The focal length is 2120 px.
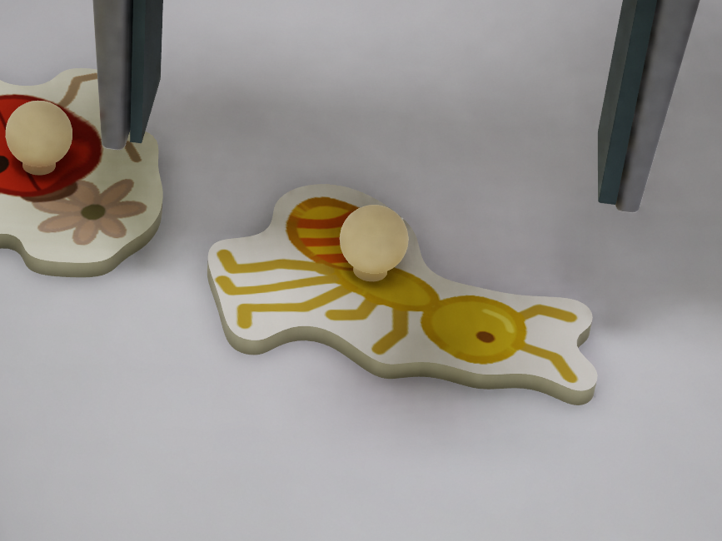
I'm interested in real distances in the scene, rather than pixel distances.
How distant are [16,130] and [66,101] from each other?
28mm

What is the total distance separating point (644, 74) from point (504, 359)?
59mm

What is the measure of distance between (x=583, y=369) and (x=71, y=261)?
3.66 inches

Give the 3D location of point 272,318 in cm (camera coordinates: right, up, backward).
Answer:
(-1.5, -0.8, -37.2)

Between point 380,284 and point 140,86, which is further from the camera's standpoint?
point 380,284

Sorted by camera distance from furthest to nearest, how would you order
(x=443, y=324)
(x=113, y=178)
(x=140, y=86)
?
(x=113, y=178), (x=443, y=324), (x=140, y=86)

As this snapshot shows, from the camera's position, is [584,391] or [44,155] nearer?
[584,391]

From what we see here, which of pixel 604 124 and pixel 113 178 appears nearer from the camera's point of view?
pixel 604 124

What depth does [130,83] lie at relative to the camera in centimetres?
35.6

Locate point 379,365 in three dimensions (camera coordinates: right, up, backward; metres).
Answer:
(0.003, -0.016, -0.366)

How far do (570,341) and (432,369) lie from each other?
2.6 cm

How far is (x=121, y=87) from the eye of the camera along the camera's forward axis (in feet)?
1.152

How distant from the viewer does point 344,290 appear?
1.247 ft

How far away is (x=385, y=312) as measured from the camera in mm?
376

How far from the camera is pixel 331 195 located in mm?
402

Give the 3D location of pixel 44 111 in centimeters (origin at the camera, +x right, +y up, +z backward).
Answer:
(-5.8, 2.9, -39.2)

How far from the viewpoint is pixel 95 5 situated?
1.121ft

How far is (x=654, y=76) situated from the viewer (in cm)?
34.1

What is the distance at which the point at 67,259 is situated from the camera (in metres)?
0.380

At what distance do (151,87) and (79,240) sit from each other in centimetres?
3.6

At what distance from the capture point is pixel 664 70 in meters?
0.340

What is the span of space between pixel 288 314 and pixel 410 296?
0.90 inches

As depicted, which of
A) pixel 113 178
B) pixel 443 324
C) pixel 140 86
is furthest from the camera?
pixel 113 178
